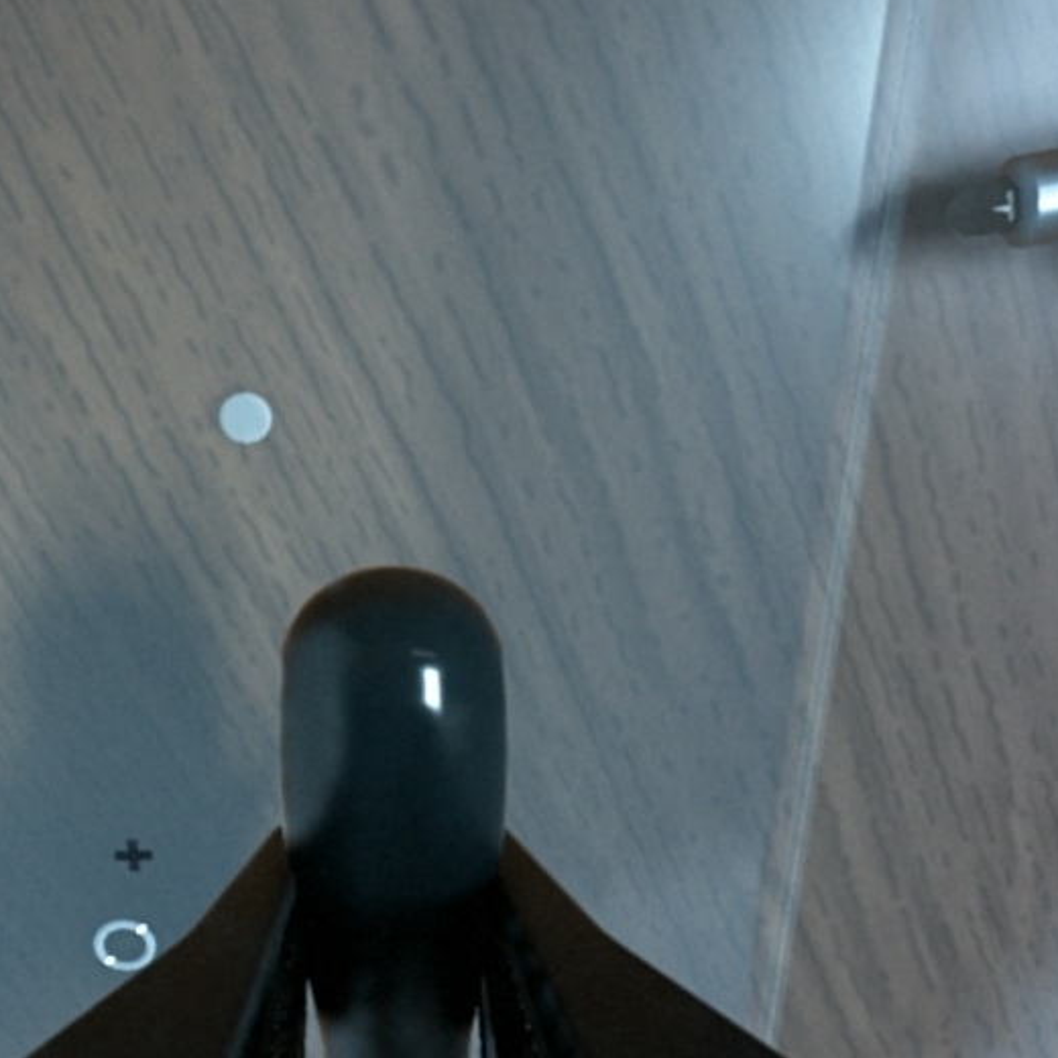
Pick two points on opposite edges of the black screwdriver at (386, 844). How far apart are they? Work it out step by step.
Physical span ≈ 2.1 cm
Endpoints: (285, 844), (502, 844)
Span in the image = 502 - 285 = 217 px
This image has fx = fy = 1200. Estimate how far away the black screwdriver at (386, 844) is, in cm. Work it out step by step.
Distance from the camera = focal length * physical span / span in the image = 1200 * 2.1 / 217 = 11.6 cm
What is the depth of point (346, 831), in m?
0.111
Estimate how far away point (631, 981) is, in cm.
9.5
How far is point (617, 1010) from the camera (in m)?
0.090
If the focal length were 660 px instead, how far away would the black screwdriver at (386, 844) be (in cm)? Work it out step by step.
Distance from the camera = focal length * physical span / span in the image = 660 * 2.1 / 217 = 6.4 cm
